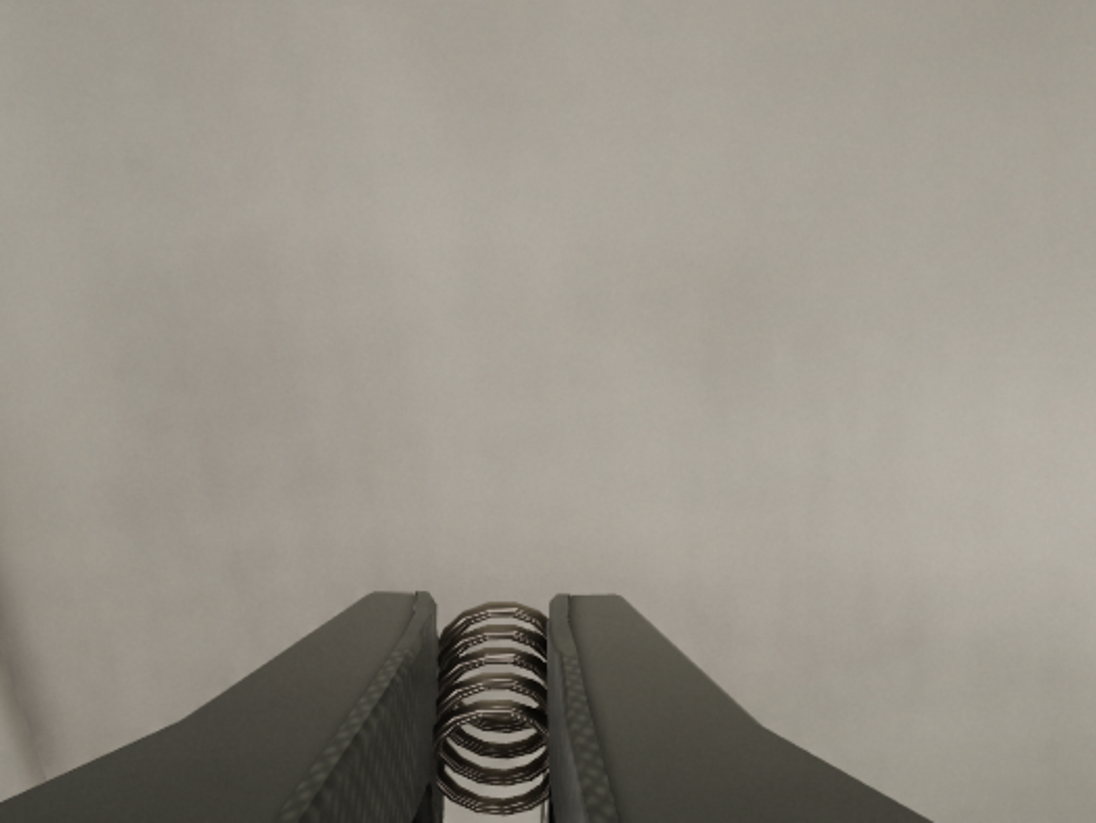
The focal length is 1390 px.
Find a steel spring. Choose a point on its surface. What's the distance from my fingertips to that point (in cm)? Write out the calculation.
Where the fingertips would meet: at (497, 673), depth ≈ 10.0 cm
Steel spring: at (460, 715), depth ≈ 8.8 cm
Forward = object depth - fingertip depth = 8.8 - 10.0 = -1.2 cm
Right of the fingertips ≈ -0.2 cm
Down from the fingertips ≈ 0.0 cm
Distance = √(forward² + right² + down²) = √((-1.2)² + (-0.2)² + 0.0²) = 1.2 cm
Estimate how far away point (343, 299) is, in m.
0.119
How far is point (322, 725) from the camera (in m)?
0.062
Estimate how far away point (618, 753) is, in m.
0.059
